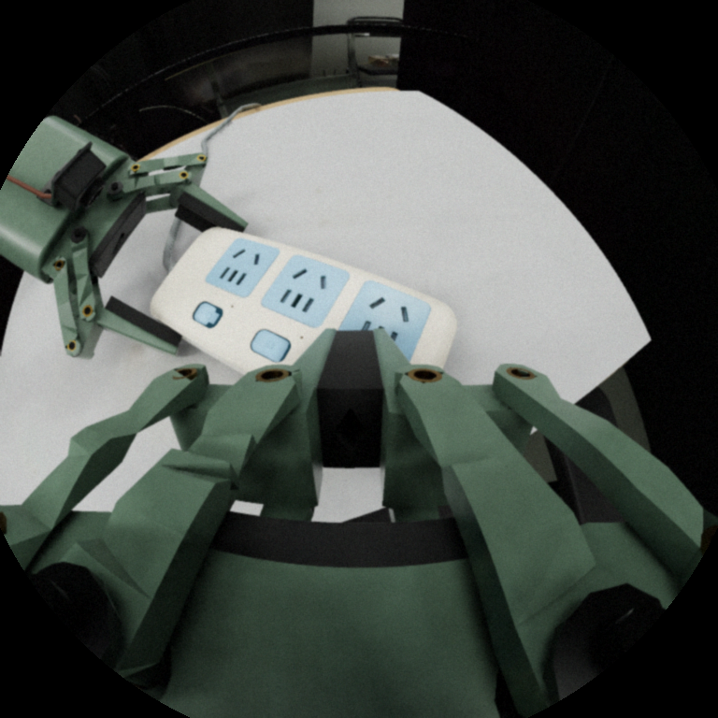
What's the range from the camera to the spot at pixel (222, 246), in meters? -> 0.14 meters or so.
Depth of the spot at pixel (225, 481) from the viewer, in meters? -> Roughly 0.02 meters.
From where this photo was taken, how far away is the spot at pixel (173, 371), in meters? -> Estimated at 0.05 meters.
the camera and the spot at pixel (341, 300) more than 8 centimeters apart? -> yep
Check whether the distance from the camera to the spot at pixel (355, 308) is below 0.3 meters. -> yep
